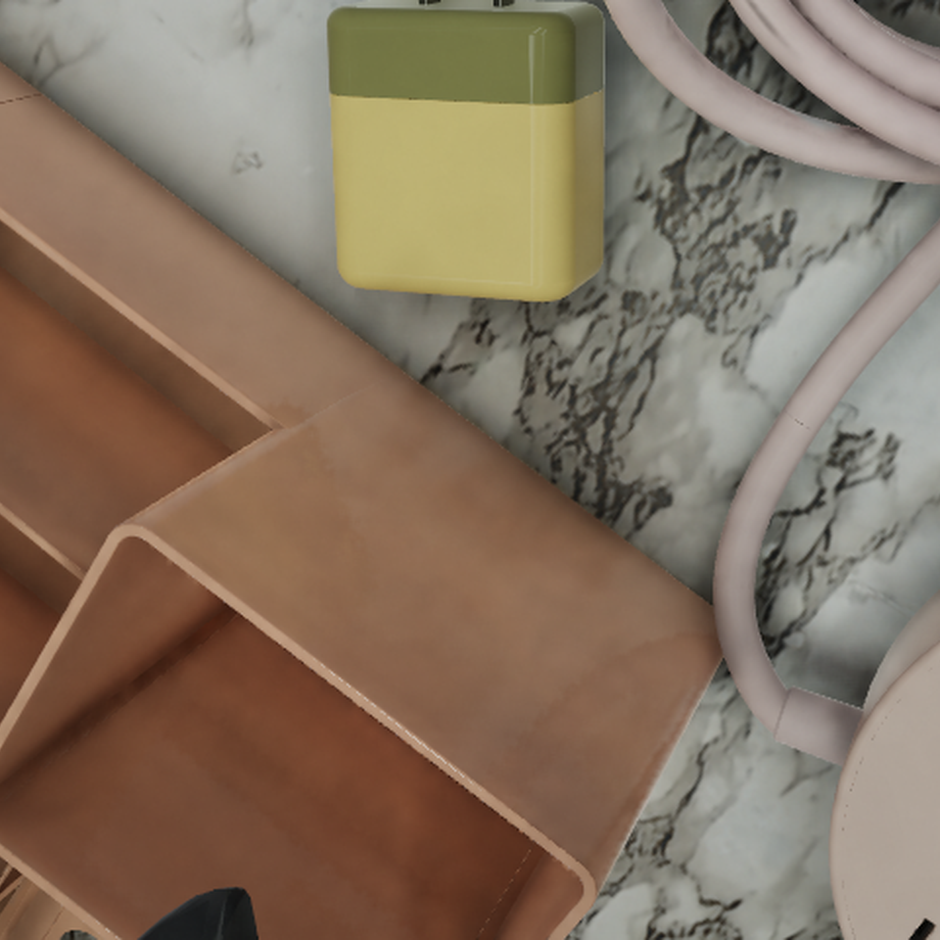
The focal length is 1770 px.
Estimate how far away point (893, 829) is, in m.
0.294
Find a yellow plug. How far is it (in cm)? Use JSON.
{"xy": [431, 94], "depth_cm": 27.9}
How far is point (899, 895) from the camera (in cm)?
29.7
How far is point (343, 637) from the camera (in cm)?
25.0
